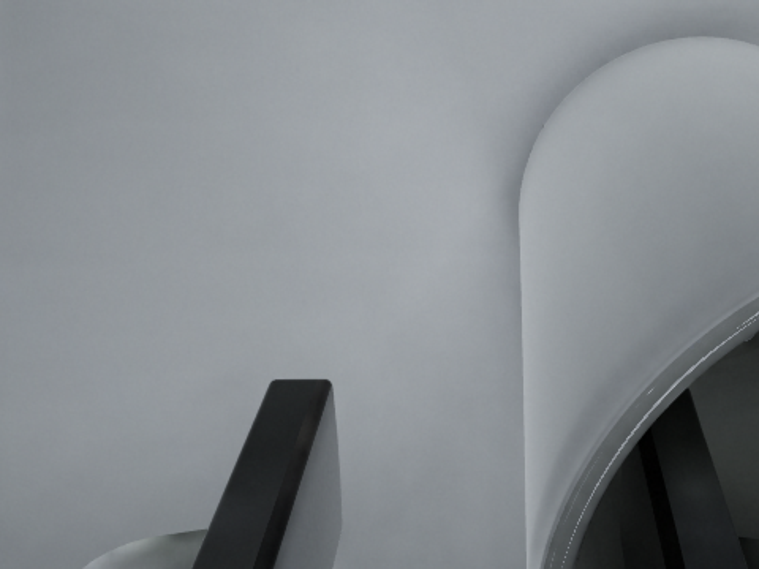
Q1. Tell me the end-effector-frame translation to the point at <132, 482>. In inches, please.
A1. 3.2 inches left, 2.9 inches down, 3.7 inches forward.

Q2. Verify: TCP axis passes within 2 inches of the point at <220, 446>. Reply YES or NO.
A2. NO.

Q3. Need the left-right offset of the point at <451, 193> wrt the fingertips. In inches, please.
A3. 0.3 inches left.

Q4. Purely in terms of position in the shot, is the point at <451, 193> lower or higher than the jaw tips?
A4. Higher.

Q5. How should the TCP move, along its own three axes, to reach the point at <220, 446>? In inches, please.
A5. 2.4 inches left, 2.5 inches down, 3.8 inches forward.

